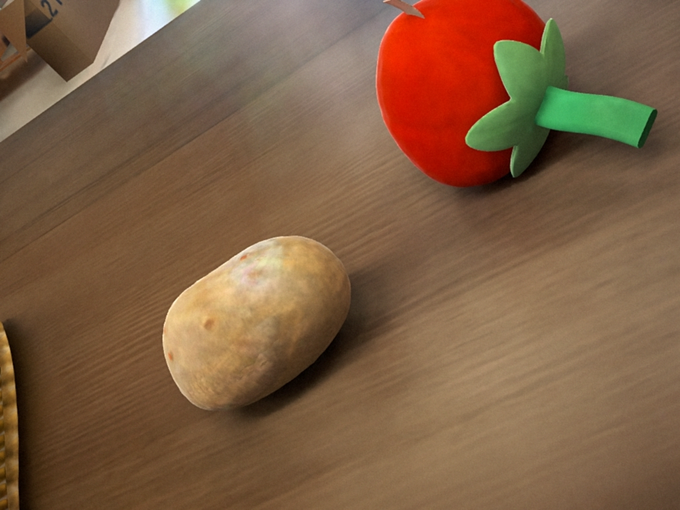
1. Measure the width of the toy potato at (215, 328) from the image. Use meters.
0.036 meters
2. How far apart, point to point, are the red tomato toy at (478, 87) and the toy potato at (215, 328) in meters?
0.091 meters
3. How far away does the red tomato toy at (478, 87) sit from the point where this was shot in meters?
0.258 meters
